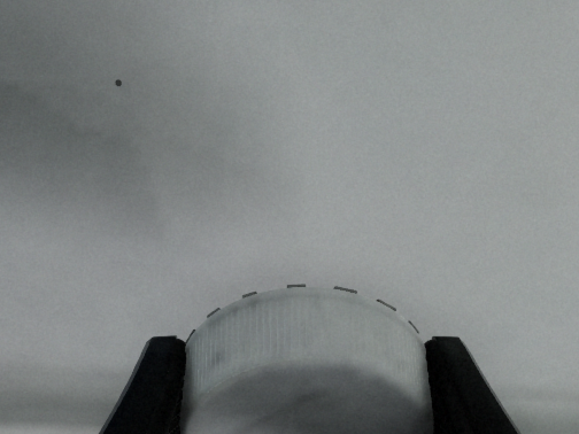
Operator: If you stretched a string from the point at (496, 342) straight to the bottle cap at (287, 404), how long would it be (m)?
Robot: Around 0.077 m.
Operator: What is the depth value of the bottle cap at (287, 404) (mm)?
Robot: Around 96 mm.
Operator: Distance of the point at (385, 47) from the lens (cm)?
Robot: Around 11.9 cm.
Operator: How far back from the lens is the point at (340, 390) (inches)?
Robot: Around 3.7 in.
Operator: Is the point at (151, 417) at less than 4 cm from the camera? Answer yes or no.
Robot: No.
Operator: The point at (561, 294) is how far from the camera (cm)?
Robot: Around 14.8 cm.
